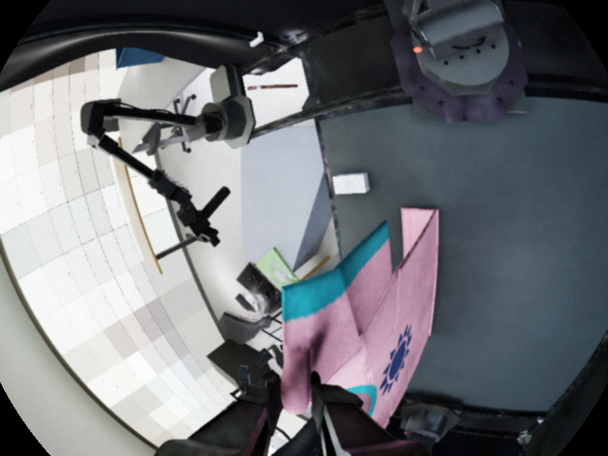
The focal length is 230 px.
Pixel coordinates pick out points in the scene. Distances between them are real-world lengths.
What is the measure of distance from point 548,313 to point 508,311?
101mm

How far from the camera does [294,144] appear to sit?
1045 mm

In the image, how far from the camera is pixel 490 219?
318 mm

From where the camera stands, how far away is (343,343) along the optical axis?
125mm

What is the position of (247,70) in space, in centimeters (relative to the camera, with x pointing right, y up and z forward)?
(-14.1, 39.4, 48.3)

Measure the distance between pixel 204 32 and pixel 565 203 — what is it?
0.657 metres

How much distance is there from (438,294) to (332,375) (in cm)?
41.0

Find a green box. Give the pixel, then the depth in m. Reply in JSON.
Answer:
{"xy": [275, 262], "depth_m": 1.436}

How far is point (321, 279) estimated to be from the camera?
0.363ft

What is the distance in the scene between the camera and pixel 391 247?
46.4 centimetres

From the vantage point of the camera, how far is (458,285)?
39.4 centimetres

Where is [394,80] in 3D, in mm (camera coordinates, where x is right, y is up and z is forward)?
(158, 257, 332)

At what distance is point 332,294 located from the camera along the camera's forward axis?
0.370 ft

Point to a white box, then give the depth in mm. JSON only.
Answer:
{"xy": [350, 182], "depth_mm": 444}

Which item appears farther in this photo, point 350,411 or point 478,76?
point 478,76

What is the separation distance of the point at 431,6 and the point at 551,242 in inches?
16.19

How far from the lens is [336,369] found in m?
0.127

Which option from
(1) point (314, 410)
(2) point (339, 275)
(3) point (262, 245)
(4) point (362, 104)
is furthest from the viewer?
(3) point (262, 245)

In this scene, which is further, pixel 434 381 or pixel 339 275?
pixel 434 381
